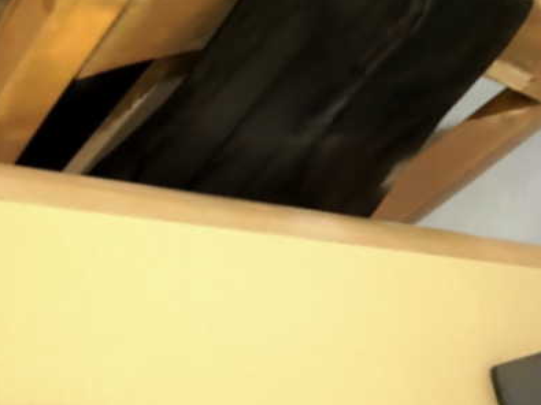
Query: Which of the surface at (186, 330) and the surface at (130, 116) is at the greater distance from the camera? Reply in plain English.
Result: For the surface at (186, 330) versus the surface at (130, 116), the deeper object is the surface at (130, 116).
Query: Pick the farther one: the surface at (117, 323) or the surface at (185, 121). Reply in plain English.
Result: Given the surface at (117, 323) and the surface at (185, 121), the farther one from the lens is the surface at (185, 121).
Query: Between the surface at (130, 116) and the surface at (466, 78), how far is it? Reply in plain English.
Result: Taking depth into account, the surface at (466, 78) and the surface at (130, 116) are 22.8 centimeters apart.
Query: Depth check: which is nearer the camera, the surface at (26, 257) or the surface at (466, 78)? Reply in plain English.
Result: Comparing the surface at (26, 257) and the surface at (466, 78), the smaller distance from the camera belongs to the surface at (26, 257).
